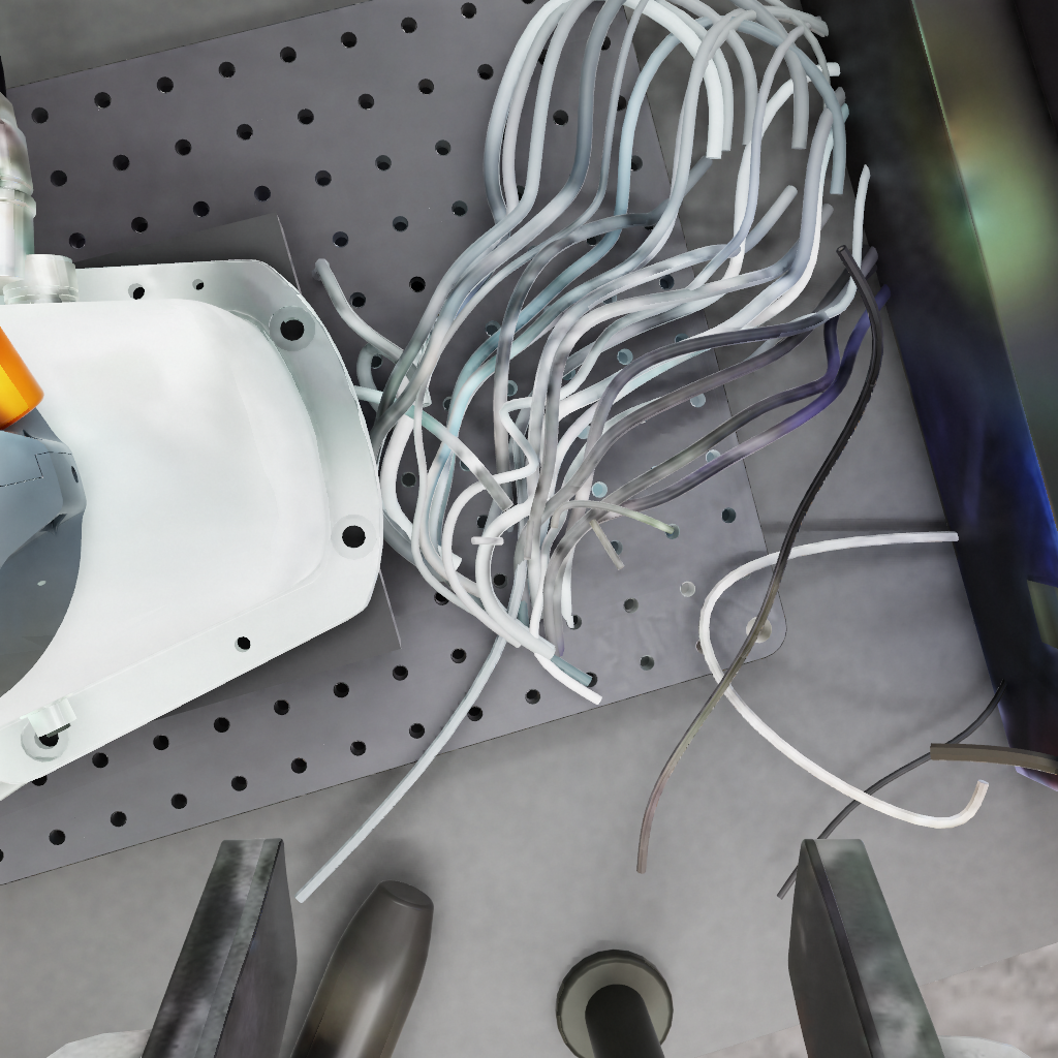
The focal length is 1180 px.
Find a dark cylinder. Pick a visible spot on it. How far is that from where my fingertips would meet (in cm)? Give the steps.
Where the fingertips would meet: at (536, 874), depth ≈ 14.6 cm
Dark cylinder: at (385, 983), depth ≈ 47.2 cm
Forward = object depth - fingertip depth = 47.2 - 14.6 = 32.6 cm
Right of the fingertips ≈ -5.8 cm
Down from the fingertips ≈ 13.9 cm
Straight-line distance = √(forward² + right² + down²) = √(32.6² + (-5.8)² + 13.9²) = 35.9 cm
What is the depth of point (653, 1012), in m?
0.512
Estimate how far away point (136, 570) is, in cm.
34.8
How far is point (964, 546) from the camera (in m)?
0.515
